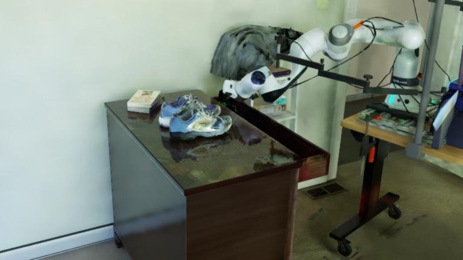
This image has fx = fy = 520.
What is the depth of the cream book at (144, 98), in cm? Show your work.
Actual size ~ 11.6 cm
Edge pixels: (131, 97), (157, 99)
Size in pixels = sqrt((157 - 131)**2 + (99 - 97)**2) = 26 px
Depth = focal length * actual size / size in pixels = 520 * 11.6 / 26 = 232.0 cm
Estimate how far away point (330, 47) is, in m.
2.381
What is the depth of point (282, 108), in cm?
281.4
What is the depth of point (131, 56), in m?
2.449
